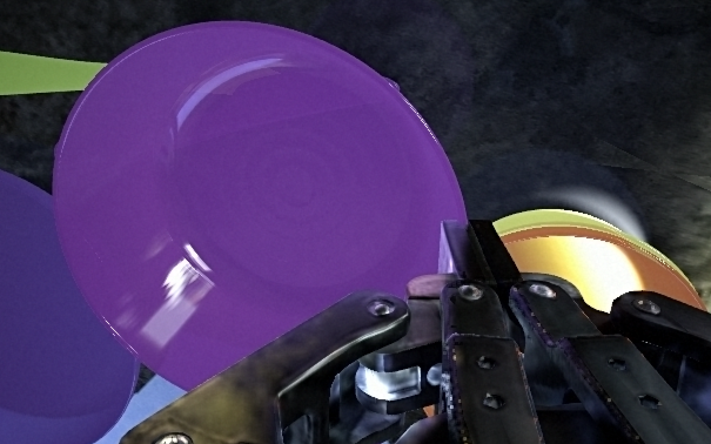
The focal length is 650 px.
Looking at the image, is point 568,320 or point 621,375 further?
point 568,320

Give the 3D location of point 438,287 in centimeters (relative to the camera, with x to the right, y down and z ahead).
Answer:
(1.8, 1.4, 14.0)

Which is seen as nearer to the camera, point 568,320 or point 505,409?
point 505,409

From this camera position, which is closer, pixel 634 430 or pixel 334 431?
pixel 634 430

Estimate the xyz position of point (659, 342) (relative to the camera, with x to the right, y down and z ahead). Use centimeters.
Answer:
(5.5, 2.2, 11.7)

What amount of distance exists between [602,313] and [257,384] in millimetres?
73

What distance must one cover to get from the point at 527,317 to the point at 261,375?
51mm

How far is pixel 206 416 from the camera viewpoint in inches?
3.67

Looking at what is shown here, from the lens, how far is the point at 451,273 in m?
0.147

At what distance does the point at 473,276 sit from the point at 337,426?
0.139 feet

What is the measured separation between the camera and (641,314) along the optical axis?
120mm

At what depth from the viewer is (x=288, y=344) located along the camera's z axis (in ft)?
0.362

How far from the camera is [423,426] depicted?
0.096 metres

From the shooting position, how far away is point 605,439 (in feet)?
0.305

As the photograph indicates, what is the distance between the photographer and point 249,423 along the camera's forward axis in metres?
0.092

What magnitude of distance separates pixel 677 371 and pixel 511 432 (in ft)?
0.201

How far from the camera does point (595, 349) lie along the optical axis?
10.3 cm

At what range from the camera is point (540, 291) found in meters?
0.127

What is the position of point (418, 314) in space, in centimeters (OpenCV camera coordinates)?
(1.3, 1.9, 13.0)

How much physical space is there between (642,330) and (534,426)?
4.4 centimetres
